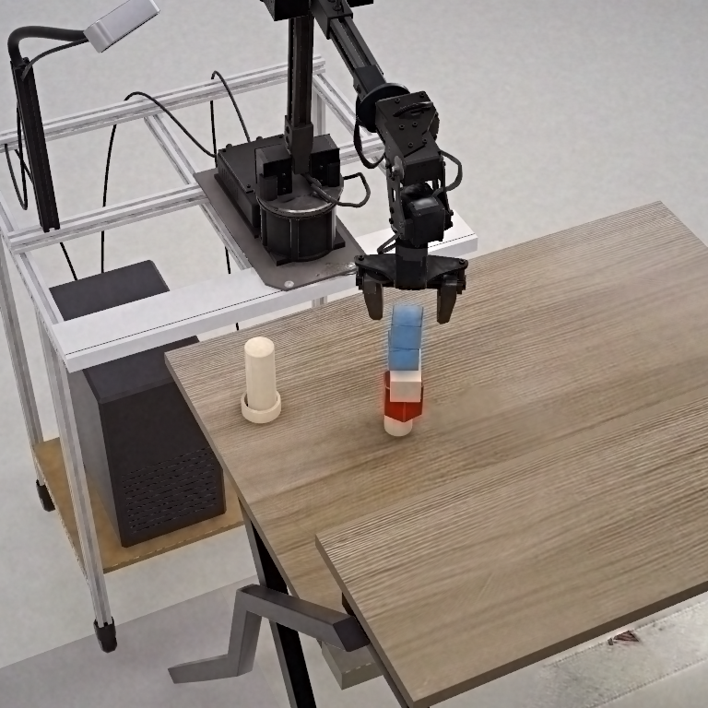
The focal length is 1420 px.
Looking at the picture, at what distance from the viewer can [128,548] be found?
2.02 m

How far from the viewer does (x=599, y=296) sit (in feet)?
5.22

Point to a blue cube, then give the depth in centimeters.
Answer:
(411, 337), 133.0 centimeters

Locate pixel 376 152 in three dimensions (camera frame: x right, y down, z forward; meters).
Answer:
(0.029, -0.258, 1.819)

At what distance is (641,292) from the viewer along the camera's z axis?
1595mm

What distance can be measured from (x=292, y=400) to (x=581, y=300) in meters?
0.36

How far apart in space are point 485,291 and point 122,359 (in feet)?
1.76

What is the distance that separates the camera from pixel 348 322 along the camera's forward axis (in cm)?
155.7

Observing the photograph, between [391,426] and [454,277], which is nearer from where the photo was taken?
[454,277]

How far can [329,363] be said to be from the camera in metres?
1.51

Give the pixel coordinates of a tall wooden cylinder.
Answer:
(264, 390)

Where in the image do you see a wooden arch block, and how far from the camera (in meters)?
(406, 389), 1.355 meters

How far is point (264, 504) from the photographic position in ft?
4.47

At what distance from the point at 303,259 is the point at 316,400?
0.22m

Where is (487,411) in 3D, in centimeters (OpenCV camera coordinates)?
(13.7, 5.9, 145.7)

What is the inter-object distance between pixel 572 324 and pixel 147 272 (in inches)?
27.49

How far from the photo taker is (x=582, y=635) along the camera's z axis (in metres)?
1.10

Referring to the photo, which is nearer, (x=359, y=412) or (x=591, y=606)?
(x=591, y=606)

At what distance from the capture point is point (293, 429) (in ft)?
4.72

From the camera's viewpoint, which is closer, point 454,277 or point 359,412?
point 454,277

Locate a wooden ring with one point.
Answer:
(252, 413)
